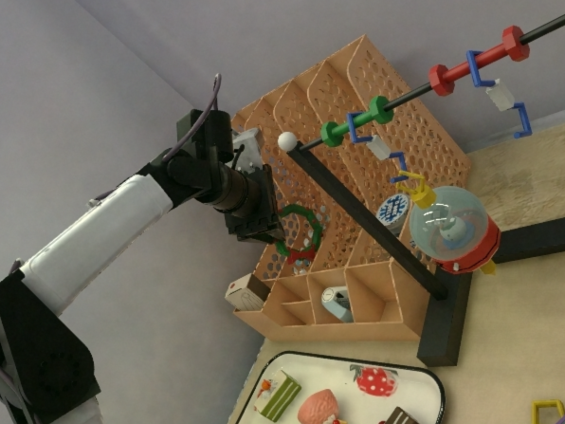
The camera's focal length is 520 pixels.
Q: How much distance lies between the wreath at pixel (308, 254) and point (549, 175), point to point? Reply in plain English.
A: A string stretched from the wreath at pixel (308, 254) to point (549, 175) would measure 358 millimeters.
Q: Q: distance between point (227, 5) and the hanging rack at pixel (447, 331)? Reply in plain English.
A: Measured point to point, point (227, 5) and the hanging rack at pixel (447, 331) are 617 millimeters apart.
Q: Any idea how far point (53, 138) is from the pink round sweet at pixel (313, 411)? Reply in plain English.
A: The actual distance between point (53, 138) and the pink round sweet at pixel (313, 411) is close to 561 millimeters.
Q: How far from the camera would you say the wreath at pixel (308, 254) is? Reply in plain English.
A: The wreath at pixel (308, 254) lies at roughly 828 millimeters from the camera.
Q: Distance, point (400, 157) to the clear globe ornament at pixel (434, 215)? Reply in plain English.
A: Taking depth into account, point (400, 157) and the clear globe ornament at pixel (434, 215) are 67 millimeters apart.
